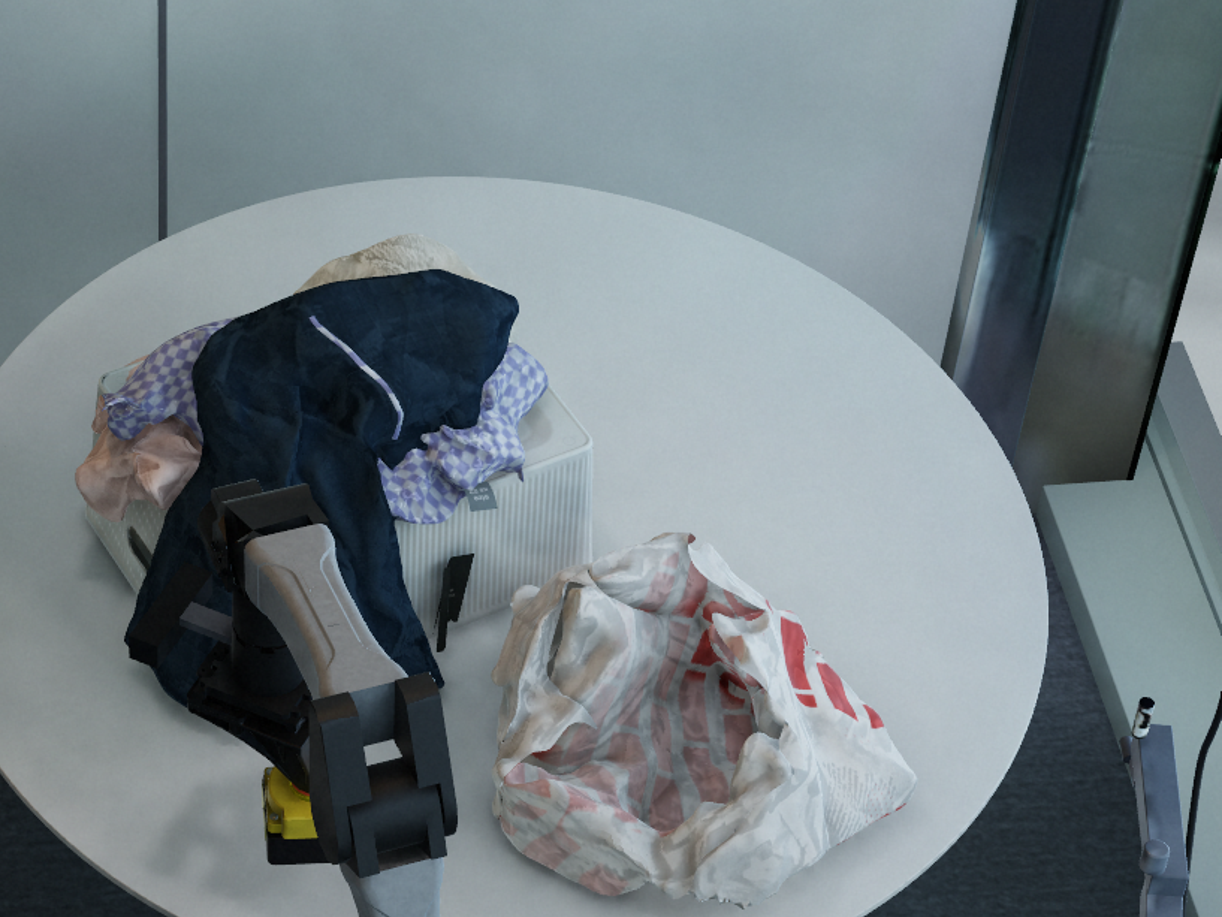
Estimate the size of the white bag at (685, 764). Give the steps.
True size ≈ 32.4 cm
Edge pixels: (555, 573), (773, 894)
Size in pixels = √((773 − 555)² + (894 − 573)²) = 388 px
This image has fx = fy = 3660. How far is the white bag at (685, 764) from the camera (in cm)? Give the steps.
Depth = focal length × true size / size in pixels = 3660 × 32.4 / 388 = 305.6 cm
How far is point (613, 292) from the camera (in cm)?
352.3
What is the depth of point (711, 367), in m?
3.458
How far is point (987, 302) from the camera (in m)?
4.237
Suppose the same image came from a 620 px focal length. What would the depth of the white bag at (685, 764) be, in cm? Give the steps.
Depth = focal length × true size / size in pixels = 620 × 32.4 / 388 = 51.8 cm
